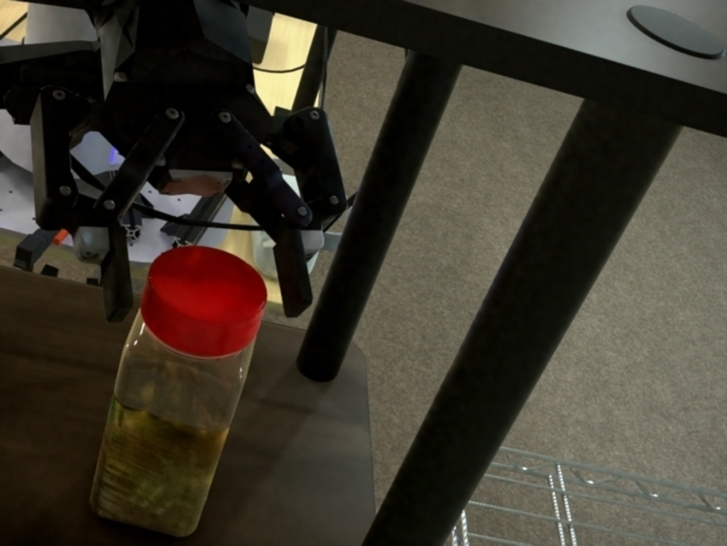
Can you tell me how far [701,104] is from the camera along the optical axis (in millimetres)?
251

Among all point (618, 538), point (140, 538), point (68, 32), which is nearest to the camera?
point (140, 538)

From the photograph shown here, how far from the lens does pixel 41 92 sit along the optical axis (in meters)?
0.440

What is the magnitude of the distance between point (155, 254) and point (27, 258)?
167 mm

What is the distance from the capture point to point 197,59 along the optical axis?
18.74 inches

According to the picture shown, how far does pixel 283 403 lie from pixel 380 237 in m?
0.125

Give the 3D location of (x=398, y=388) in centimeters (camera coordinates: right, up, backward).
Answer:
(7.8, -25.7, -223.9)

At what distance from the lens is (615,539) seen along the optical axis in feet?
6.904

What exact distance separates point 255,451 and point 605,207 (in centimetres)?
34.2

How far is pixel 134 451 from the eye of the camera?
483mm

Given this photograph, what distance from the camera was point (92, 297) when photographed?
0.644 m

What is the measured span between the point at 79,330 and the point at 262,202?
187 millimetres

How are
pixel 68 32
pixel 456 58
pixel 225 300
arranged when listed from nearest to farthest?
1. pixel 456 58
2. pixel 225 300
3. pixel 68 32

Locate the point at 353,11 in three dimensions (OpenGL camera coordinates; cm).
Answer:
(-0.2, 6.1, -23.3)

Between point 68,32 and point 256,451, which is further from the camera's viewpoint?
point 68,32

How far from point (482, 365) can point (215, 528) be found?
25.2 cm

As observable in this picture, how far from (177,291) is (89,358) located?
182 mm

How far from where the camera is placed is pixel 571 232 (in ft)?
0.987

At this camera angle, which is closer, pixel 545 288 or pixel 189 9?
pixel 545 288

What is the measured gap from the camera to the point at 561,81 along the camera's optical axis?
24.6 cm

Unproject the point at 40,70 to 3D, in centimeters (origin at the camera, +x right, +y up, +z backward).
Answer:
(-16.9, 10.6, -52.6)

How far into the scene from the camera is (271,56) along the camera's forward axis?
5.852ft

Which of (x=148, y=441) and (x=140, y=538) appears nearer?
(x=148, y=441)
